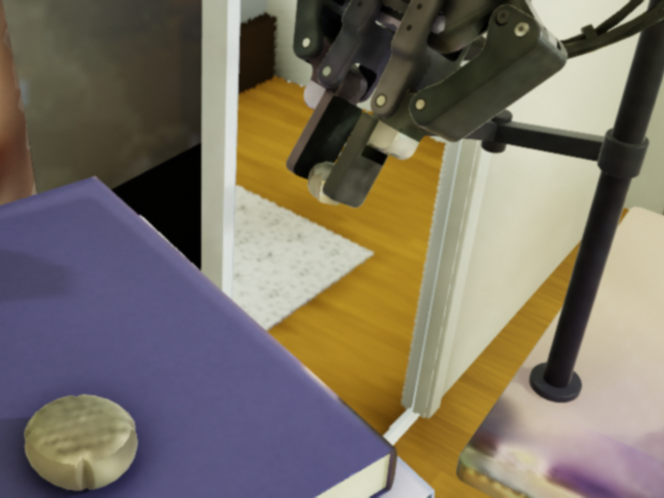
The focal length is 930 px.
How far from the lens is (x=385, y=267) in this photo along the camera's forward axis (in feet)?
6.590

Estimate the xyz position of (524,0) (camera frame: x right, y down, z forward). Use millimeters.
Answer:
(72, -94, 348)

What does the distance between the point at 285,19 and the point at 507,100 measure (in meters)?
1.022

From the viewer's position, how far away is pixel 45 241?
444 mm

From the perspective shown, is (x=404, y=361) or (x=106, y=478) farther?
(x=404, y=361)

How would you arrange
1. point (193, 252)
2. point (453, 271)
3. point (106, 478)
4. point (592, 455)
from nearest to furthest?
point (106, 478) < point (592, 455) < point (193, 252) < point (453, 271)

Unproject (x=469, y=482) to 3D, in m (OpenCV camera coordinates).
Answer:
(0.162, 0.276, 1.090)

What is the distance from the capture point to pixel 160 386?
369mm

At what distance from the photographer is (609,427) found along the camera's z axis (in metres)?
1.143

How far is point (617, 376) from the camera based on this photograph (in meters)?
1.221

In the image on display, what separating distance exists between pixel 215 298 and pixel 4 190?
1001mm

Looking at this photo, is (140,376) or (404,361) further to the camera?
(404,361)

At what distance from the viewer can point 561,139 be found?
1058 millimetres

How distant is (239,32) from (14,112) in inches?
12.70

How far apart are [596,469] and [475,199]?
45.97 inches

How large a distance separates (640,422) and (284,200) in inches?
26.35

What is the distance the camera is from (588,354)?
4.114ft

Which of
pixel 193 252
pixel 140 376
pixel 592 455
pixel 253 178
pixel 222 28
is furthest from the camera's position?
pixel 193 252

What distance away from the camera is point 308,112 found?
148.8cm

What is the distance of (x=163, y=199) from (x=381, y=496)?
73.12 inches

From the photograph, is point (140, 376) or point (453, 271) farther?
point (453, 271)

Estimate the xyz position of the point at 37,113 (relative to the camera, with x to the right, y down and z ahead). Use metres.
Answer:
(-0.610, -0.281, 1.942)

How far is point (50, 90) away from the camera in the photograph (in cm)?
194.6
